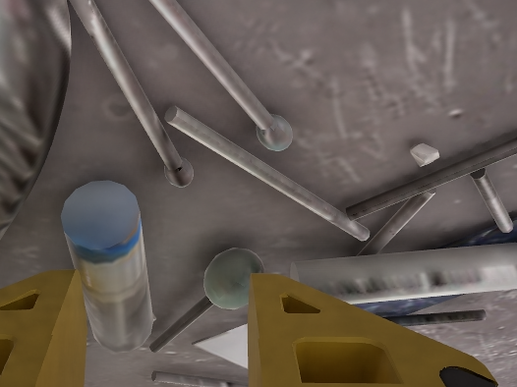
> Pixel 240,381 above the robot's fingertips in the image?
Nope.
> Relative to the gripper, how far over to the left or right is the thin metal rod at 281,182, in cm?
Roughly 1.7 cm to the right.
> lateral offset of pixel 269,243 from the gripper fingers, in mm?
17 mm to the right, roughly.
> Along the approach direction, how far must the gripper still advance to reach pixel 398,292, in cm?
0.8 cm along the approach axis.
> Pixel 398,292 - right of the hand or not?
Yep.
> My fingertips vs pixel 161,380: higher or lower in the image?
The fingertips are higher in the image.
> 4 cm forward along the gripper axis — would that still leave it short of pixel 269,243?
Nope.
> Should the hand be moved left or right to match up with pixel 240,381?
Hmm, right.
